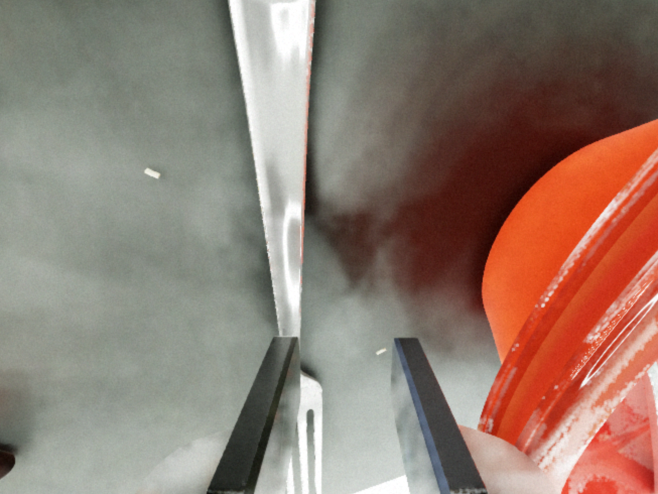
**Question:** Not the pixel distance, the real one: how far is point <465, 154> from point <161, 221>?
**Answer:** 0.090 m

**Question:** which one is more distant point <465, 154> or point <483, 252>
**Answer:** point <483, 252>

**Question:** Who's farther from the camera here, point <582, 50> or point <604, 477>?
**Answer:** point <604, 477>

**Question:** Tell me the distance between the camera and point <360, 38>.
**Answer:** 0.058 m

**Question:** Distance of point <161, 221> from the lens?
**Answer:** 0.069 m

**Question:** Camera distance of point <126, 74>?
**Answer:** 0.054 m

